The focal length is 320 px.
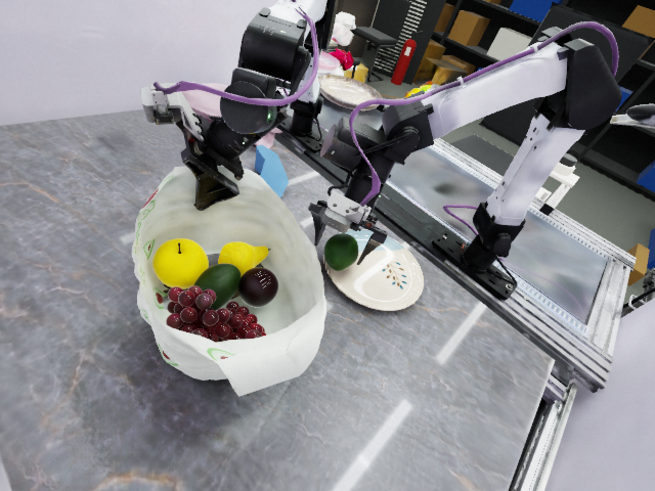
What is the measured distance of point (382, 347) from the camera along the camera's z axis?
0.54 m

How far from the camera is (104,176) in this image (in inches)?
25.81

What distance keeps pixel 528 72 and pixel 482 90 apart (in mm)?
58

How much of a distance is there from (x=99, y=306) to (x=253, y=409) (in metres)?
0.27

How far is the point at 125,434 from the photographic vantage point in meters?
0.37

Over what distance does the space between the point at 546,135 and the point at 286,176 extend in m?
0.52

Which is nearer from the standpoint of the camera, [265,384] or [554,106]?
[265,384]

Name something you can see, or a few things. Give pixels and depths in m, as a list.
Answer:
- large green fruit (346, 254): 0.584 m
- dark purple mangosteen (266, 286): 0.494 m
- yellow round fruit (183, 264): 0.476 m

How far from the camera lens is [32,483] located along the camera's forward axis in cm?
32.8

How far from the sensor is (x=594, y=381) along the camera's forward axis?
60.7 cm

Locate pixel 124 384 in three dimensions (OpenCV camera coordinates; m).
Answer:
(-0.258, 0.176, 0.409)

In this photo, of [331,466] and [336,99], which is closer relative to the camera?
[331,466]

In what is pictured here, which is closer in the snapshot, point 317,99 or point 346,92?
point 317,99

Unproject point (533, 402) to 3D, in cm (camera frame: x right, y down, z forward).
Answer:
(34.4, 26.2, 53.8)

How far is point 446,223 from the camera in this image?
2.754 feet

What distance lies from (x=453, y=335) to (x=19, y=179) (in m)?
0.85

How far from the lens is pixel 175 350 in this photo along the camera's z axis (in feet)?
1.17

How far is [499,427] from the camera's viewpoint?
19.43 inches
